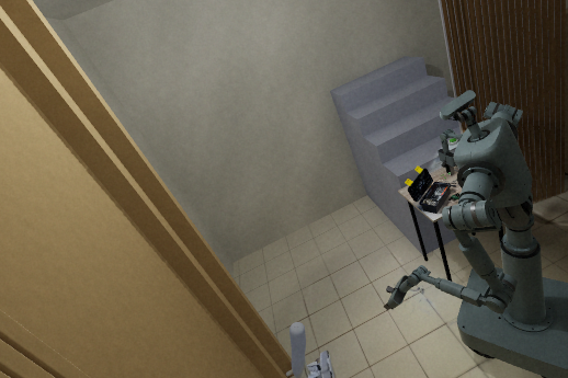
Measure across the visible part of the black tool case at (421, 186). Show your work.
Actual size ≈ 27.3 cm
Opposite edges: (408, 178), (443, 202)
Size in pixels = √((443 − 408)² + (202 − 178)²) = 42 px
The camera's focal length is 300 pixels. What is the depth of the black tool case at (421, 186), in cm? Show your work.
Depth = focal length × actual size / size in pixels = 300 × 27.3 / 42 = 195.0 cm
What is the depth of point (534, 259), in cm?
137.6
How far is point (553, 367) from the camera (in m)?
1.430
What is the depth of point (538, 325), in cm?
156.5
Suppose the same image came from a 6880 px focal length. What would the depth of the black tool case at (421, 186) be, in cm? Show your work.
Depth = focal length × actual size / size in pixels = 6880 × 27.3 / 42 = 4472.0 cm
